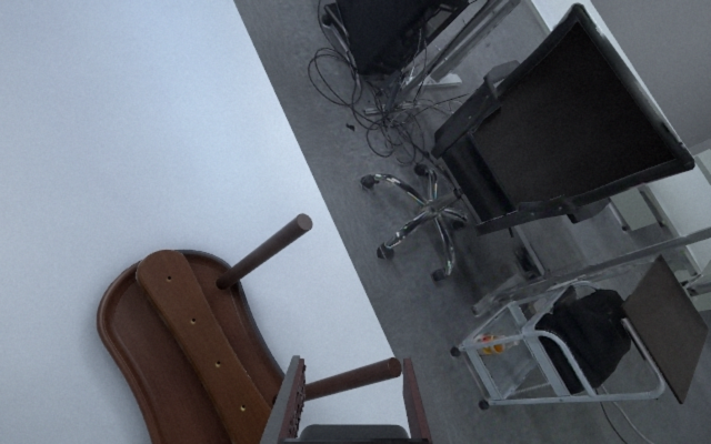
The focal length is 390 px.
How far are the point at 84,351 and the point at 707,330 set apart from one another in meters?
1.682

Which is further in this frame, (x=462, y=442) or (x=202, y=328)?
(x=462, y=442)

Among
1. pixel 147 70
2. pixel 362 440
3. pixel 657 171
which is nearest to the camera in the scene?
pixel 362 440

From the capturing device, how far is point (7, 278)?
0.340 m

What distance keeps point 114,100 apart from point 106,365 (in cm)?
29.3

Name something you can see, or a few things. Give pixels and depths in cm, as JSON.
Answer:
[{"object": "brown wooden dowel", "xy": [333, 382], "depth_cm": 33.7}, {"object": "brown wooden board", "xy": [239, 393], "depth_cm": 36.7}]

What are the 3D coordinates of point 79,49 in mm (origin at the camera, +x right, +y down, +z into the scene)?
(-321, -201, 454)

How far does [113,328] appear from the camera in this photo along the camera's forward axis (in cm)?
35.4

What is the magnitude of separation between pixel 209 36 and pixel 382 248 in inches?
42.68

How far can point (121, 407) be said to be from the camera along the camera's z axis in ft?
1.133

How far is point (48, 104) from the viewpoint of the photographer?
1.353 feet

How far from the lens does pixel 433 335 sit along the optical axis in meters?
1.555

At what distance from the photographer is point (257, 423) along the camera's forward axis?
1.199 feet

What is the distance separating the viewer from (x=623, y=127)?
0.864 meters

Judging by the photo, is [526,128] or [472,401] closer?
[526,128]

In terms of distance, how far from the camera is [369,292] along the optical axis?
1476 millimetres

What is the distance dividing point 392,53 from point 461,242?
36.52 inches

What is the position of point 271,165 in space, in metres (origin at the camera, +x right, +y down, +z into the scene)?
(-0.114, -0.076, 0.529)
